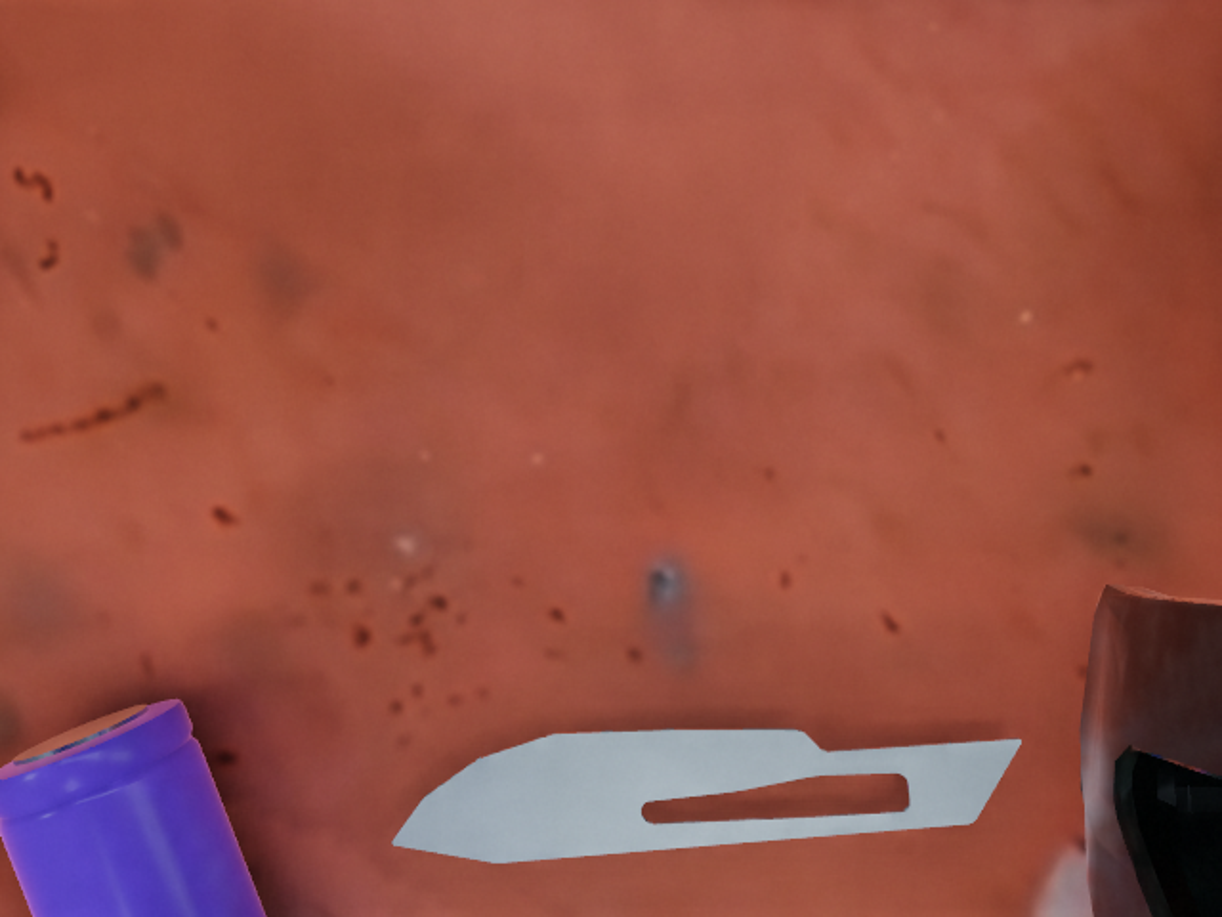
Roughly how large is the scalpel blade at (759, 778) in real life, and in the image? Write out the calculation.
Real size ≈ 5.6 cm
Opposite edges: (416, 807), (1011, 757)
Size in the image = √((1011 - 416)² + (807 - 757)²) = 597 px
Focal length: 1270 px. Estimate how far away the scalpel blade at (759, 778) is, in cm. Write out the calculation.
Distance = focal length · real size / size in the image = 1270 · 5.6 / 597 = 11.9 cm
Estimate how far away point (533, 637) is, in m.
0.12
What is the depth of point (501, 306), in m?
0.12
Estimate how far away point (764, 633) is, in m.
0.12
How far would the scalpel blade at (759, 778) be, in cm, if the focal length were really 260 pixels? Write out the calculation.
Distance = focal length · real size / size in the image = 260 · 5.6 / 597 = 2.4 cm
